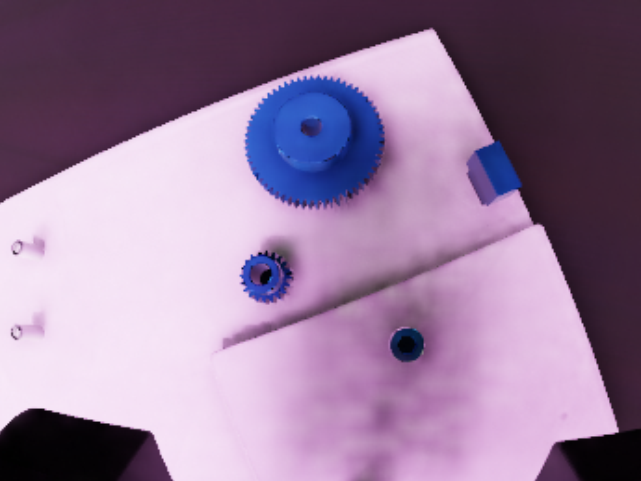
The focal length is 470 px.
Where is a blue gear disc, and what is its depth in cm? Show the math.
Position in the image: (326, 166)
Opposite edges: (243, 142), (384, 142)
Apparent size = 384 - 243 = 141 px
True size ~ 6.2 cm
Depth = focal length * true size / apparent size = 470 * 6.2 / 141 = 20.7 cm
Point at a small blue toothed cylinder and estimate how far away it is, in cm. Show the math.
Position in the image: (251, 281)
Opposite edges: (261, 302), (273, 252)
Apparent size = sqrt((273 - 261)**2 + (302 - 252)**2) = 51 px
True size ~ 2.1 cm
Depth = focal length * true size / apparent size = 470 * 2.1 / 51 = 19.4 cm
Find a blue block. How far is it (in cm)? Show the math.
Position in the image: (484, 162)
Opposite edges: (478, 148), (503, 198)
Apparent size = sqrt((503 - 478)**2 + (198 - 148)**2) = 56 px
True size ~ 2.2 cm
Depth = focal length * true size / apparent size = 470 * 2.2 / 56 = 18.5 cm
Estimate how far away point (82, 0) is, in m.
0.248
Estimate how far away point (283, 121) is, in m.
0.193
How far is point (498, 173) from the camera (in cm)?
17.9
